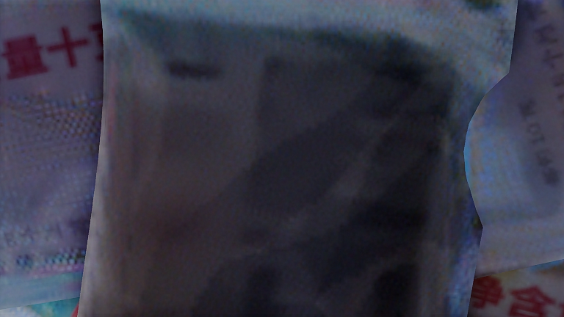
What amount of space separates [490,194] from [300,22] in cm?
5.4

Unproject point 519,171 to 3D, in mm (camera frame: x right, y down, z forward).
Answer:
(49, 3, 135)

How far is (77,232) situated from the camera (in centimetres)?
14.0

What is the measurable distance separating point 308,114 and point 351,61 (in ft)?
0.045

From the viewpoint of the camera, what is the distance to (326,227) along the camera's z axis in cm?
13.6

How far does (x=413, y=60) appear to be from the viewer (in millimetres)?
135

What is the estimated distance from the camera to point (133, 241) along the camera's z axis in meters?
0.130

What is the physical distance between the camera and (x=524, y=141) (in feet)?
0.438

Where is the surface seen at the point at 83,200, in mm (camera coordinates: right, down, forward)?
(-42, 9, 138)

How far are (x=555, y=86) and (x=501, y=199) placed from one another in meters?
0.025

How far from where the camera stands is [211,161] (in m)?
0.132

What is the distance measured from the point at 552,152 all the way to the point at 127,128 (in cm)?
8.4

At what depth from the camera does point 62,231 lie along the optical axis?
0.460 feet

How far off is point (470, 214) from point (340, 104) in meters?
0.037

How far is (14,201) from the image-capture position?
5.47 inches

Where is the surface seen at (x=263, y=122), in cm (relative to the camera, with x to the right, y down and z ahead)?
(-0.4, -0.7, 13.4)

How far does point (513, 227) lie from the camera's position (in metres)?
0.138

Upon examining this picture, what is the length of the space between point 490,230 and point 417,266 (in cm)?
1.7
